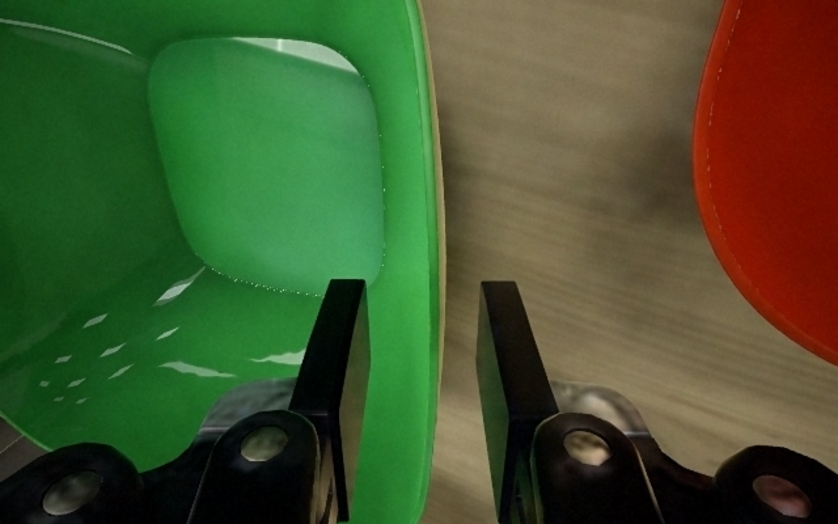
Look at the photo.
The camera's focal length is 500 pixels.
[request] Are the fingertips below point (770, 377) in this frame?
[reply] nope
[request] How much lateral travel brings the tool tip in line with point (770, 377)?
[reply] right: 121 millimeters
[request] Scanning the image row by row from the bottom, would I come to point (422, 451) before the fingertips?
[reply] yep
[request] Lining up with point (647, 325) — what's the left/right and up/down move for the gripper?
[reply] right: 82 millimeters; down: 45 millimeters
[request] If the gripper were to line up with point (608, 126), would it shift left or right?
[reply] right
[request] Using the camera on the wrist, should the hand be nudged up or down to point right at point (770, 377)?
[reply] down
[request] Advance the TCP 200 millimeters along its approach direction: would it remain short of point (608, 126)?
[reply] nope
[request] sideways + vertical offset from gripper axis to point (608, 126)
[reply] right: 58 millimeters; up: 24 millimeters
